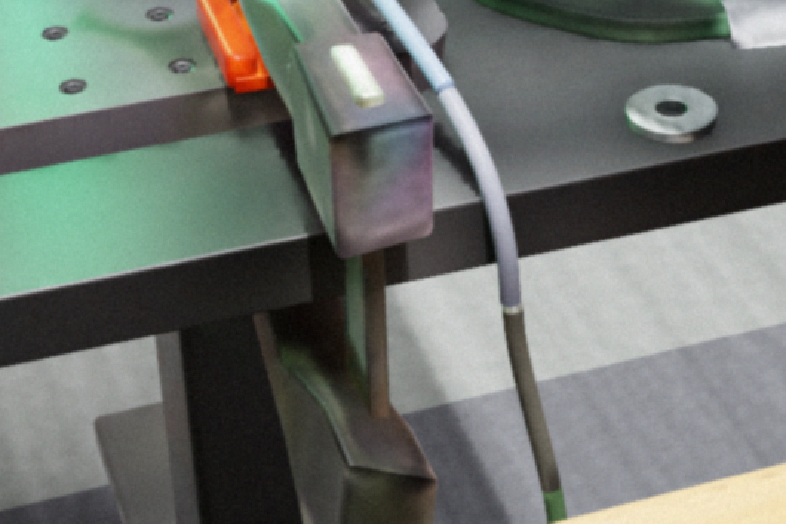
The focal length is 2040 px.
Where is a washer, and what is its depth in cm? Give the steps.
Position in the image: (651, 100)
Edges: (626, 114), (717, 114)
Size in the image = 717 − 626 = 91 px
Real size ≈ 2.0 cm
Depth = focal length × real size / size in the image = 2040 × 2.0 / 91 = 44.8 cm
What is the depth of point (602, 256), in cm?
180.3
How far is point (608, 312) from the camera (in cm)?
173.6
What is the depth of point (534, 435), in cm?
46.2
